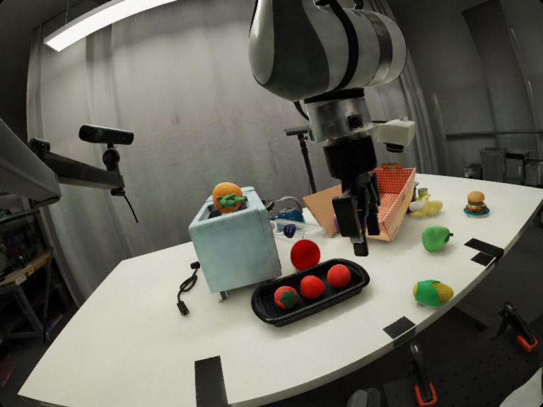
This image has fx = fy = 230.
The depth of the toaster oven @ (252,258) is 0.519 meters.
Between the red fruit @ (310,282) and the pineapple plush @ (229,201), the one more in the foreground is the red fruit.
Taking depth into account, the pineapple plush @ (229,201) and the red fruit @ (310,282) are 0.263 meters apart.
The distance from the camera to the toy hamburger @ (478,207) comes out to 0.543 meters.
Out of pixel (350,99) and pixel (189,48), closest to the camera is pixel (350,99).
